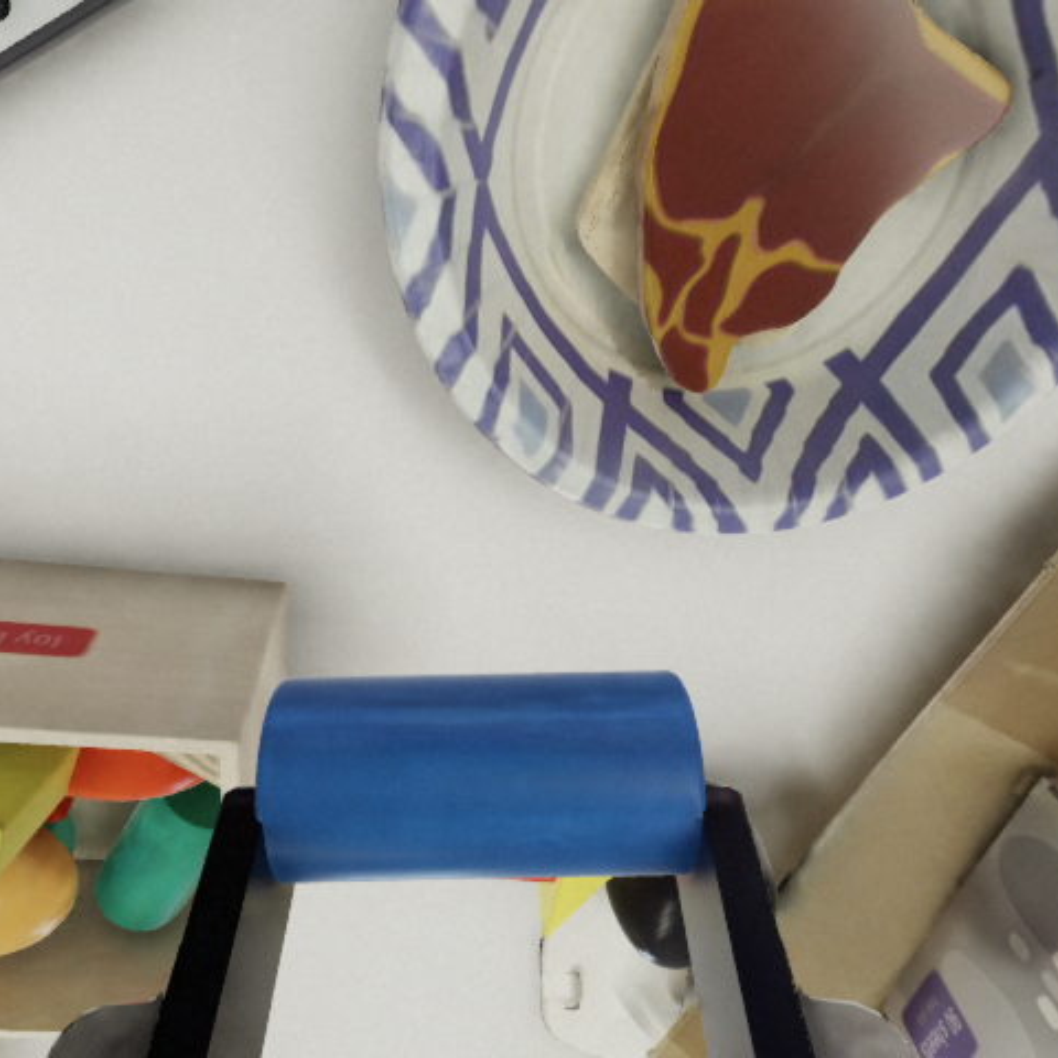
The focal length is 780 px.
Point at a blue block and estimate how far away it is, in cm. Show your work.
Pixel: (450, 816)
Endpoints: (255, 780), (702, 771)
Span in pixels = √((702 − 255)² + (780 − 771)²) = 447 px
True span ≈ 5.9 cm
Depth = focal length × true span ÷ span in pixels = 780 × 5.9 ÷ 447 = 10.3 cm
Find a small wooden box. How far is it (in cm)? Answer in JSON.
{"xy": [201, 702], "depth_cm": 18.0}
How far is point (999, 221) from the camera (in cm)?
16.5
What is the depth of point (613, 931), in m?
0.317
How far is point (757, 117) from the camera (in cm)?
15.0
